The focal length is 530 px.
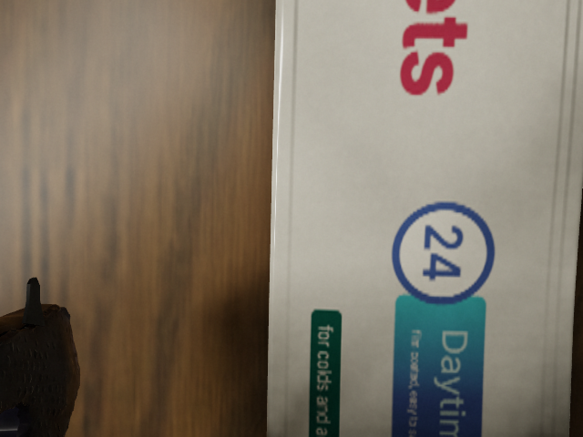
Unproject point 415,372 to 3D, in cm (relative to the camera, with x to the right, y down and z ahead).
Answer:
(2.0, 2.5, 8.4)

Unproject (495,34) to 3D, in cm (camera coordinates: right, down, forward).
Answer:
(3.1, -2.8, 8.0)

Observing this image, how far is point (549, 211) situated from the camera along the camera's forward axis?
82 millimetres

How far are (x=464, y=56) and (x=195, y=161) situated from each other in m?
0.06

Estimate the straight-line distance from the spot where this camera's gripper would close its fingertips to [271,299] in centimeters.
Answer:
1.5

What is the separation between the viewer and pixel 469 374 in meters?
0.08

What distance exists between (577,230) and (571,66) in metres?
0.03

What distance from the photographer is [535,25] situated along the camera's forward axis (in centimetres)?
7.9

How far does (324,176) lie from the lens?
0.271 ft

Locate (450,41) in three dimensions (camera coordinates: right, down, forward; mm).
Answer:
(24, -27, 80)

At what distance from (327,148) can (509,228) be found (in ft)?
0.10

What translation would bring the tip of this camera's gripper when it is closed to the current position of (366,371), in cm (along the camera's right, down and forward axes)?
(0.4, 0.7, 0.7)

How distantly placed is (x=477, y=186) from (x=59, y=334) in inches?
2.53

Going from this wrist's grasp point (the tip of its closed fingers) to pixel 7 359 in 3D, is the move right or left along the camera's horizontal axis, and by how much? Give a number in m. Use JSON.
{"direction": "left", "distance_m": 0.039}

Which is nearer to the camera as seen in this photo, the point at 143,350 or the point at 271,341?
the point at 271,341

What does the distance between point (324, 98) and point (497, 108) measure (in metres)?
0.03

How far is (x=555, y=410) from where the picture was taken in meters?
0.08

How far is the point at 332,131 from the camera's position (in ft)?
0.27

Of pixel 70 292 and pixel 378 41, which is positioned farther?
pixel 70 292

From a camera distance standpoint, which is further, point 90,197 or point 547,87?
point 90,197

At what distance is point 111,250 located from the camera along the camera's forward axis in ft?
0.37

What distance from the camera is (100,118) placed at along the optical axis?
4.38 inches

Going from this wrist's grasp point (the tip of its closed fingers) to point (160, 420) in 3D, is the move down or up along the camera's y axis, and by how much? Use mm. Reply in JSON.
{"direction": "down", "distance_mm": 27}

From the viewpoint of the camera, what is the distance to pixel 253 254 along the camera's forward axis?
0.11 meters

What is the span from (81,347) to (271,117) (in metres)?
0.07
